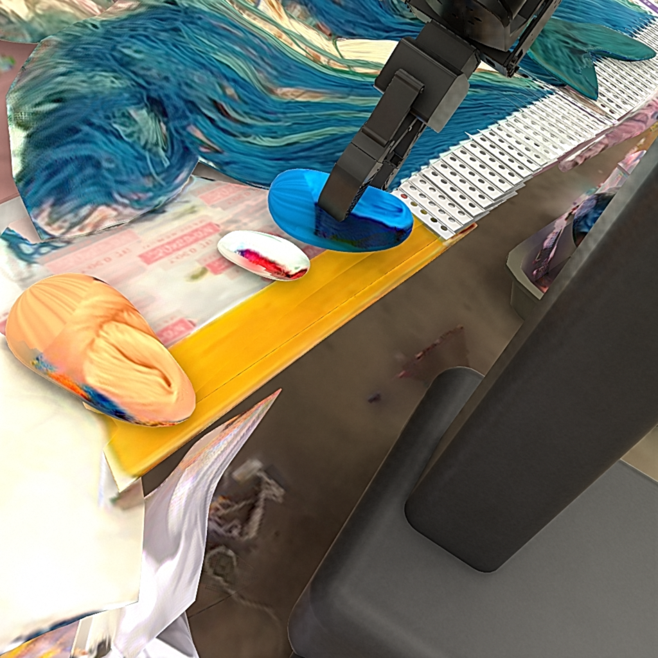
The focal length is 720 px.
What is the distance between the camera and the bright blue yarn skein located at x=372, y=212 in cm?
59.8 centimetres
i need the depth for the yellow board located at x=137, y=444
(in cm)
47.4 centimetres
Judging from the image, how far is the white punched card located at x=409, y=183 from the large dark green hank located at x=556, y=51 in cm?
34.4 centimetres
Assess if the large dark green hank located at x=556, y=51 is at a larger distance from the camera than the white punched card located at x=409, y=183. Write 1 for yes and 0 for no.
1
